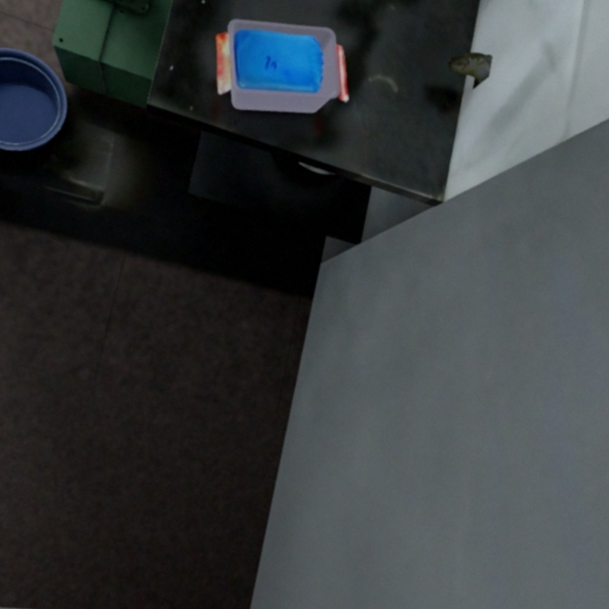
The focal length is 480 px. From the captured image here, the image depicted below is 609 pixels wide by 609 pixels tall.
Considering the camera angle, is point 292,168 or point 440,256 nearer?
point 440,256

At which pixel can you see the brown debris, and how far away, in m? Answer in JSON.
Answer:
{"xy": [468, 66], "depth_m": 0.964}

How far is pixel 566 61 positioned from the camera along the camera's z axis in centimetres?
75.1

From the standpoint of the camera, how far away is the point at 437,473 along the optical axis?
796 millimetres

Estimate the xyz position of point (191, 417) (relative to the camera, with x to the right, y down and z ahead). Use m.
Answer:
(-0.374, 0.379, 1.585)

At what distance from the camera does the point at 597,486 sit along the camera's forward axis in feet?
1.711

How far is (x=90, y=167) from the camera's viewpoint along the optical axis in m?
1.562

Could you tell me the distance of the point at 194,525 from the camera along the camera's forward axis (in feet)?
5.111

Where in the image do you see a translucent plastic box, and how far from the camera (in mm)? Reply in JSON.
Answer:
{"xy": [289, 100], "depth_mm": 864}

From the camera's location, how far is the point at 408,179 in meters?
0.987

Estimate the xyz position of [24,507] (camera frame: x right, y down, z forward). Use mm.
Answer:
(-842, 614, 1423)

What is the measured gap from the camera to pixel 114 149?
1588 millimetres

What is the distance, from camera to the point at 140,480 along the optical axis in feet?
4.994

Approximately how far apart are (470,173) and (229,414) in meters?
1.086

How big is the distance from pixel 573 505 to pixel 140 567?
4.609 feet

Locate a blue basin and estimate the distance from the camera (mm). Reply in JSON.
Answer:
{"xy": [19, 118], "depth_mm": 1510}

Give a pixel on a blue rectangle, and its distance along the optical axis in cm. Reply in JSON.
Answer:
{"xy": [301, 55], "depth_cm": 84.8}

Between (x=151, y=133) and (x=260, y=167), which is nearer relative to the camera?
(x=260, y=167)

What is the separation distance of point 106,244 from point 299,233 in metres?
0.645

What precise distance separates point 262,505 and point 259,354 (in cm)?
51.9

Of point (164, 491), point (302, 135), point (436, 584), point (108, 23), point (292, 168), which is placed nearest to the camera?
point (436, 584)
